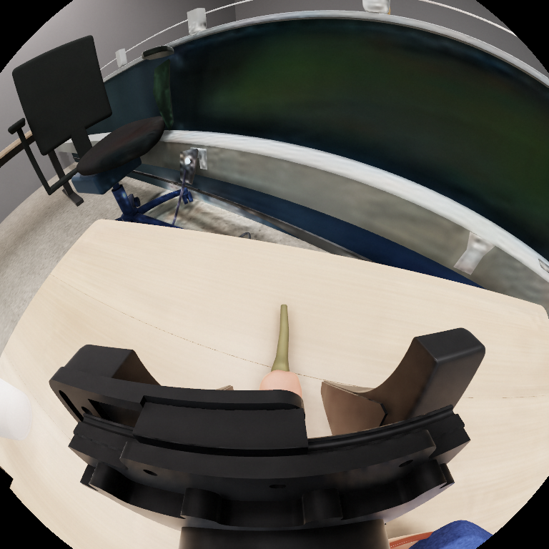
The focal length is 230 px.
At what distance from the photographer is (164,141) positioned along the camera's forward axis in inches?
27.57

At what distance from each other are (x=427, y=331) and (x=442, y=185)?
0.489 meters

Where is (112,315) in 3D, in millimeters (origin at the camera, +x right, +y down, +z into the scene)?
(-181, 46, 216)

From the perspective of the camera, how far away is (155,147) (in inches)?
29.52

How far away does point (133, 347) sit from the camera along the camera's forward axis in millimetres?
194

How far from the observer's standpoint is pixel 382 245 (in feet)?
2.383

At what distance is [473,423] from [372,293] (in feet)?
0.576

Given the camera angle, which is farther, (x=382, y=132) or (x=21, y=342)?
(x=382, y=132)

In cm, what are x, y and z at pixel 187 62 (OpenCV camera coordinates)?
(-32.2, -78.6, 57.4)

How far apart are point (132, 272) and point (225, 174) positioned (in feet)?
1.660

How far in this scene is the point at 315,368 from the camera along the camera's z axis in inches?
7.21

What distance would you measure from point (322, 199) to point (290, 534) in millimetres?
571

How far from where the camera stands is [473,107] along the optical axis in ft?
0.945

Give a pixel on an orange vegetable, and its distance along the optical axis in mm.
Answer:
(281, 377), 156 mm

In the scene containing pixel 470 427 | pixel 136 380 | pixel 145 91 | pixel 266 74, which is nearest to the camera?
pixel 136 380

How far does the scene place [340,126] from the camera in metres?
0.530

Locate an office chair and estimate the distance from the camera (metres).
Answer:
(88, 106), 0.619 metres

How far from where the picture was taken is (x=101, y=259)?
0.894ft

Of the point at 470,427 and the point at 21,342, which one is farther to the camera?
the point at 21,342
